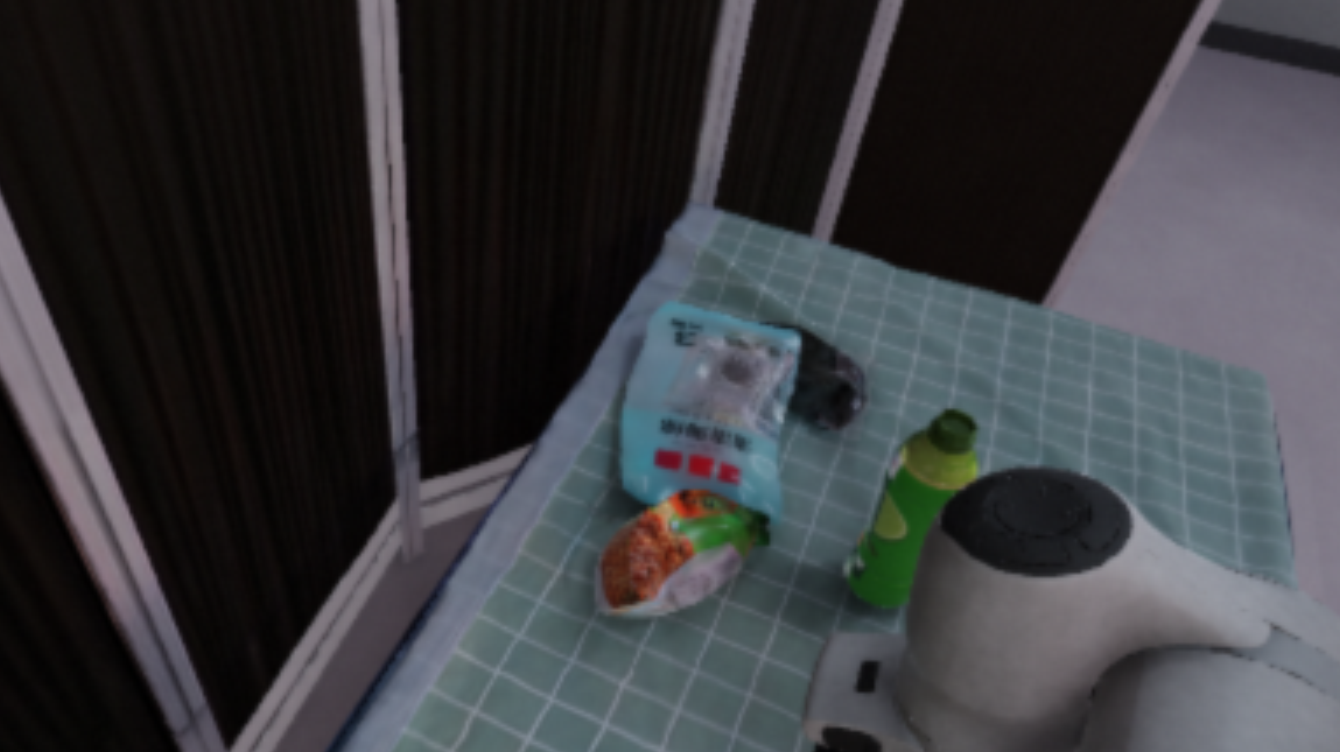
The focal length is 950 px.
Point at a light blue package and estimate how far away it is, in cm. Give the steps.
Location: (673, 417)
Edge pixels: (623, 395), (783, 422)
Size in the image = √((783 − 623)² + (422 − 395)²) = 162 px
Real size ≈ 16.8 cm
Distance = focal length × real size ÷ size in the image = 950 × 16.8 ÷ 162 = 98.5 cm
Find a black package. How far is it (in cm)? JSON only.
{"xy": [823, 372], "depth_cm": 103.2}
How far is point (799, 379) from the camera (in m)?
1.016
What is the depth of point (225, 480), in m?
1.038
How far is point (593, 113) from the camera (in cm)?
125.8
